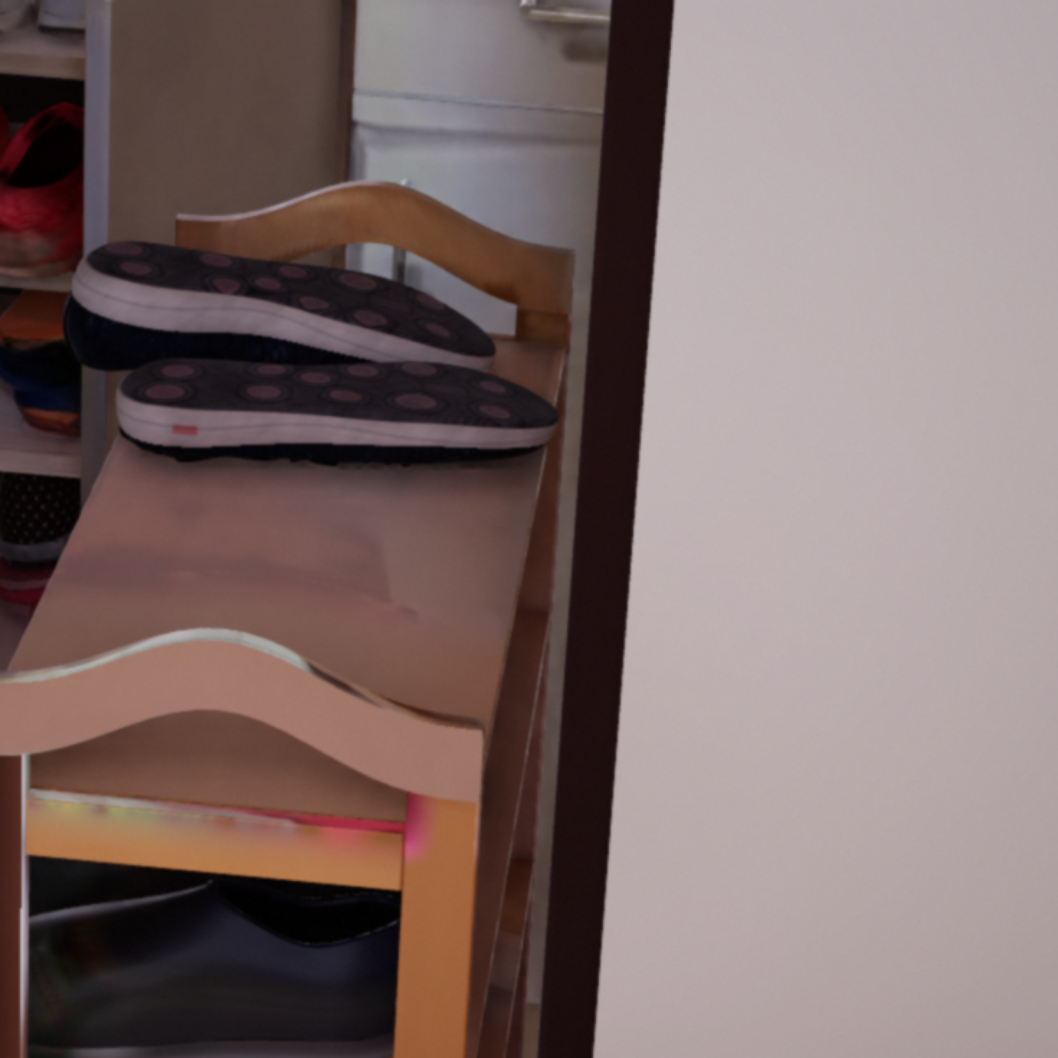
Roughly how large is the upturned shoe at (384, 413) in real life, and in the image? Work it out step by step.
Actual size ≈ 25.7 cm
Edges: (116, 410), (558, 416)
Size in the image = √((558 - 116)² + (416 - 410)²) = 442 px
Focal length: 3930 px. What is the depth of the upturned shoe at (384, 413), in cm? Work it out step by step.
Distance from the camera = focal length × actual size / size in the image = 3930 × 25.7 / 442 = 228.5 cm
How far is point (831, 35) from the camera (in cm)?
144.3
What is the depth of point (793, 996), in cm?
160.5
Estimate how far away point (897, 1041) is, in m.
1.608
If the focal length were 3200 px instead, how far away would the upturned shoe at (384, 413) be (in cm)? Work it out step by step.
Distance from the camera = focal length × actual size / size in the image = 3200 × 25.7 / 442 = 186.1 cm
